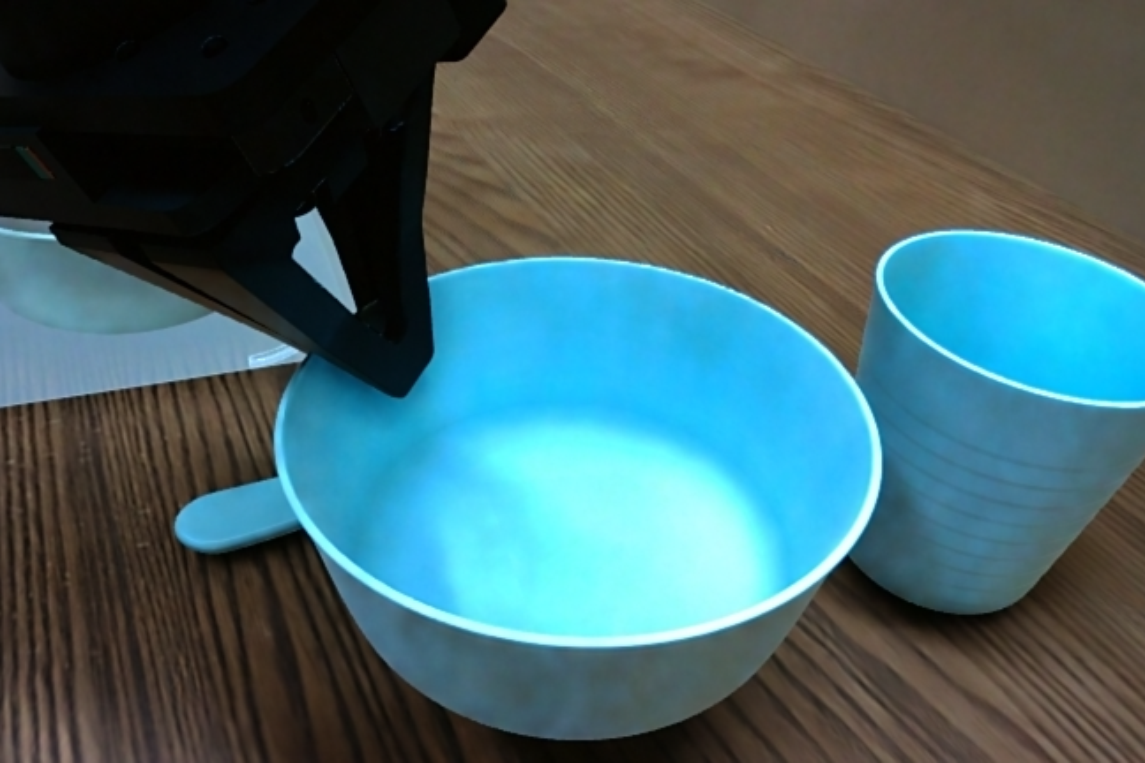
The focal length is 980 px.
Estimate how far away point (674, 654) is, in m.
0.155
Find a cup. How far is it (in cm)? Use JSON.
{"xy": [1008, 456], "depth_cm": 21.9}
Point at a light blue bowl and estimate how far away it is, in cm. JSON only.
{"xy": [469, 520], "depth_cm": 23.2}
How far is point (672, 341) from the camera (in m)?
0.243
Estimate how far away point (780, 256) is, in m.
0.419
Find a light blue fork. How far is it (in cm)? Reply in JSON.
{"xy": [207, 528], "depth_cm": 26.2}
